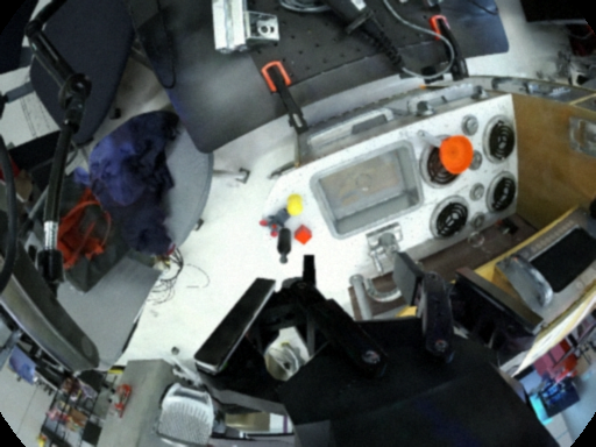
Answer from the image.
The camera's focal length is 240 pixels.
Input: Give me the depth of the blue shirt at (x=126, y=182). I need it in millimeters. Write numbers in words.
Output: five hundred fifty-eight millimetres
Input: Is point (x=167, y=214) more remote from the camera than the gray plush mouse at (x=279, y=221)?
Output: yes
Input: Compare the depth of the navy cloth at (x=136, y=220) and point (x=537, y=332). Which is farther?
Output: the navy cloth at (x=136, y=220)
